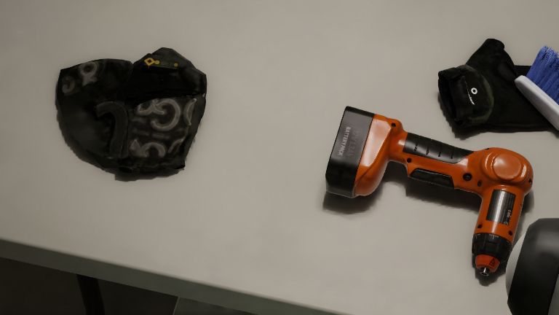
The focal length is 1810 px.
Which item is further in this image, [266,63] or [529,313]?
[266,63]

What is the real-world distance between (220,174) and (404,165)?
0.795 ft

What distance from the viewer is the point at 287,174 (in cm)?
237.6

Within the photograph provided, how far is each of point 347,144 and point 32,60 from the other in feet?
1.551

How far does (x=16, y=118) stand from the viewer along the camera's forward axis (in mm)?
2431

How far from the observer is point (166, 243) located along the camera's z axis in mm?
2327

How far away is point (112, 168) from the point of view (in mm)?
2377

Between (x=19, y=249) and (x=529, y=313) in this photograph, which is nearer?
(x=529, y=313)

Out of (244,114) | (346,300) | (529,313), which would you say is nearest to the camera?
(529,313)

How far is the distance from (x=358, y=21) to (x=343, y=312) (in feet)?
1.463

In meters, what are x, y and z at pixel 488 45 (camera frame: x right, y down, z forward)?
(0.283, -0.151, 2.448)

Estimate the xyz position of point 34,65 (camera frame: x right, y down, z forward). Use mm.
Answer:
(-335, -126, 2475)

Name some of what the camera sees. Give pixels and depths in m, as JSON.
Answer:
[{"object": "orange drill", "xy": [381, 139], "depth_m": 2.308}]

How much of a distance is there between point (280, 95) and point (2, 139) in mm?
377

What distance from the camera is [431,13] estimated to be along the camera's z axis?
8.215ft

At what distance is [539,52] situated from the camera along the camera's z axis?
240.6cm

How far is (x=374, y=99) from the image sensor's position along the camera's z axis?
2433 millimetres

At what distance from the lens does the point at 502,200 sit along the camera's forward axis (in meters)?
2.285
